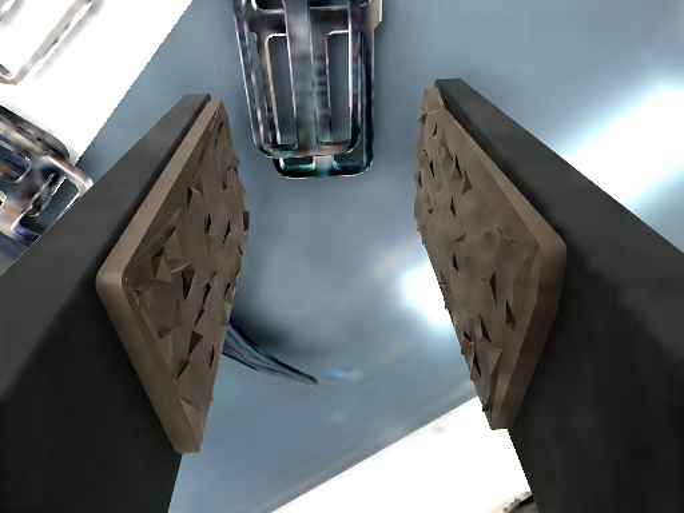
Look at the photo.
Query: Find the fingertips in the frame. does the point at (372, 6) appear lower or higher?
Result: higher
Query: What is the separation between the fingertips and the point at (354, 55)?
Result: 0.018 metres
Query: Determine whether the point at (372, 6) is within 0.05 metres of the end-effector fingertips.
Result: yes
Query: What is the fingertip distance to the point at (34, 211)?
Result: 0.060 metres
